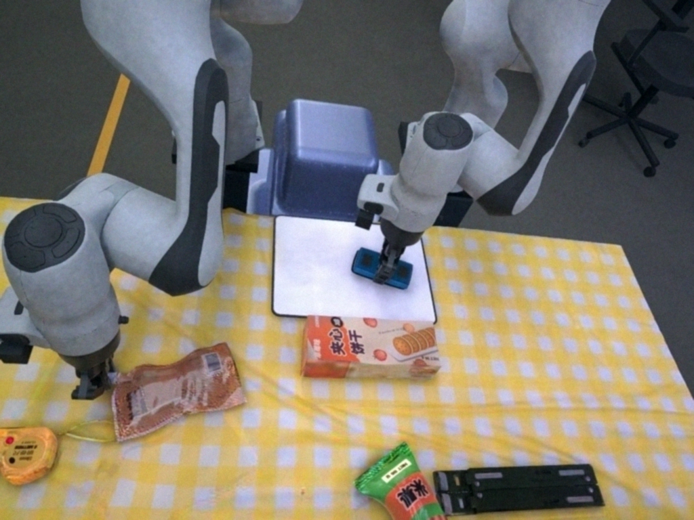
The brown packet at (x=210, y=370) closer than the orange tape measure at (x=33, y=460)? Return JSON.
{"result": false}
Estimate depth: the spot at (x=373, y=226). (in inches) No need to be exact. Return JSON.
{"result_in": 41}
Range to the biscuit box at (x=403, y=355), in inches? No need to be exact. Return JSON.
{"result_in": 33}
